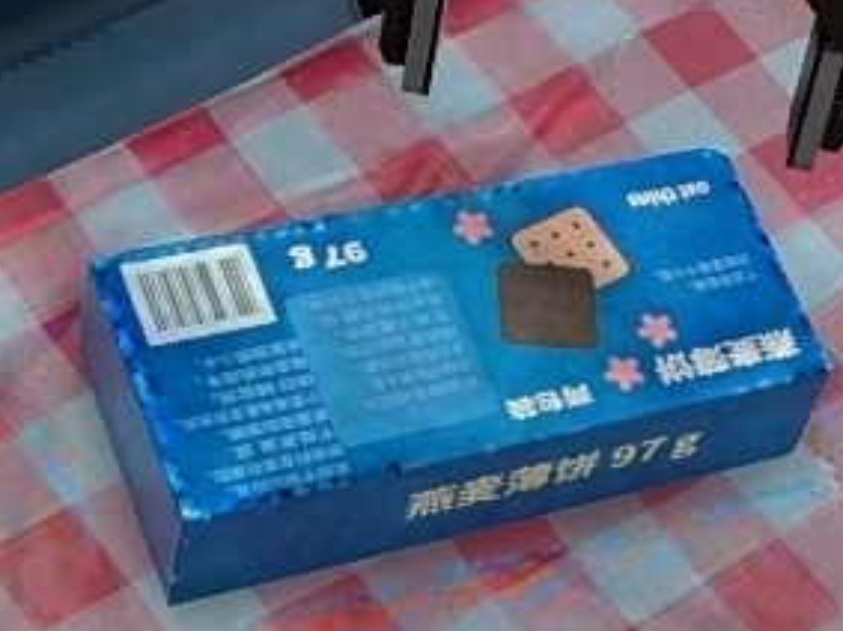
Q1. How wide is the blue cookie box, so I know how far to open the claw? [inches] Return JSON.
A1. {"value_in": 4.1}

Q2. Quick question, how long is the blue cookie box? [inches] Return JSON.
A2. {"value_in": 8.5}

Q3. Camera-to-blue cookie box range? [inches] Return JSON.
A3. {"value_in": 38.2}

